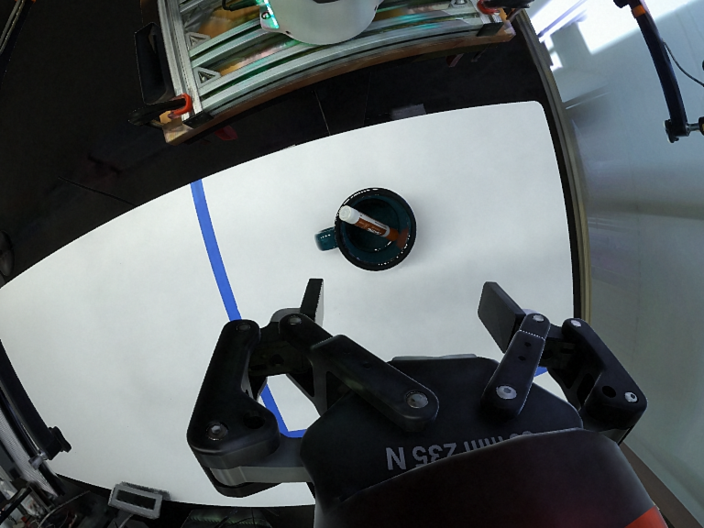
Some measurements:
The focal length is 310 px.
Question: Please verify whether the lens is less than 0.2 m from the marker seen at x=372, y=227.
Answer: No.

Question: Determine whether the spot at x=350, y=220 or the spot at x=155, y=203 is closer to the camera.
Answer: The spot at x=350, y=220.

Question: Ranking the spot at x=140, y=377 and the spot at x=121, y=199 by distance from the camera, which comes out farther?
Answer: The spot at x=121, y=199.

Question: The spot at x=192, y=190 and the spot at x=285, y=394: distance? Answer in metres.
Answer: 0.396 m.

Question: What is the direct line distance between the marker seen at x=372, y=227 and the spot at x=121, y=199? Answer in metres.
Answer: 1.400 m.

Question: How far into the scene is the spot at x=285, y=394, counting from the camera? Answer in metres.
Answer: 0.526 m.

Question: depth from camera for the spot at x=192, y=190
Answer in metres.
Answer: 0.455 m.

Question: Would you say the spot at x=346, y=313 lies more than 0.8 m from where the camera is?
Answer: No.

